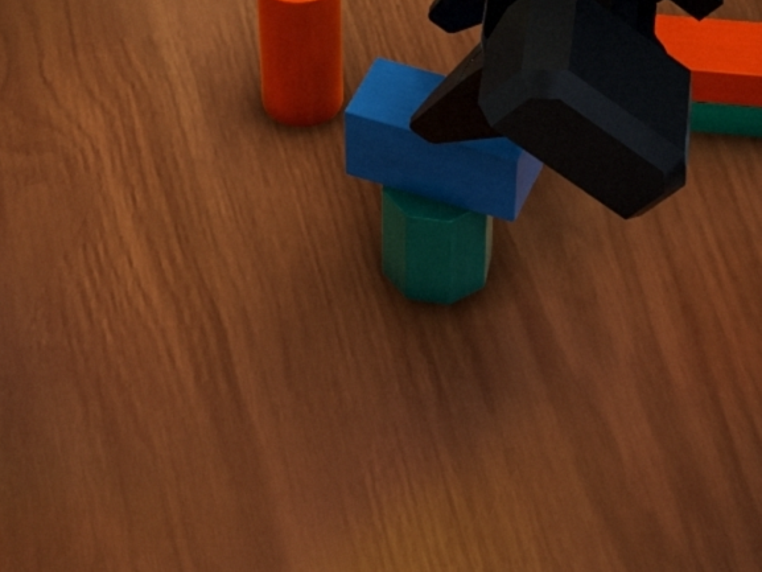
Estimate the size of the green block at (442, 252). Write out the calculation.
Physical span: about 3.7 cm
Endpoints: (381, 238), (489, 263)
Apparent span = sqrt((489 - 381)^2 + (263 - 238)^2) = 111 px
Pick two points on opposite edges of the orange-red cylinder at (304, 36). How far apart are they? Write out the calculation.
Physical span: about 2.9 cm
Endpoints: (258, 38), (342, 35)
Apparent span = sqrt((342 - 258)^2 + (38 - 35)^2) = 84 px
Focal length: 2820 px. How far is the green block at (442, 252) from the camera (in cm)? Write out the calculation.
Distance = focal length * physical span / apparent span = 2820 * 3.7 / 111 = 94.0 cm
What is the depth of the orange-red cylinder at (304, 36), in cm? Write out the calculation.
Distance = focal length * physical span / apparent span = 2820 * 2.9 / 84 = 97.4 cm
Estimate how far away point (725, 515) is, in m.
0.878
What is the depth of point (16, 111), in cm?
101.1
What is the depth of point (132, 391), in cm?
91.8
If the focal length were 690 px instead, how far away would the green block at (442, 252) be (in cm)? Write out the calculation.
Distance = focal length * physical span / apparent span = 690 * 3.7 / 111 = 23.0 cm
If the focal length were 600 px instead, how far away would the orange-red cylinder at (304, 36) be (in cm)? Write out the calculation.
Distance = focal length * physical span / apparent span = 600 * 2.9 / 84 = 20.7 cm
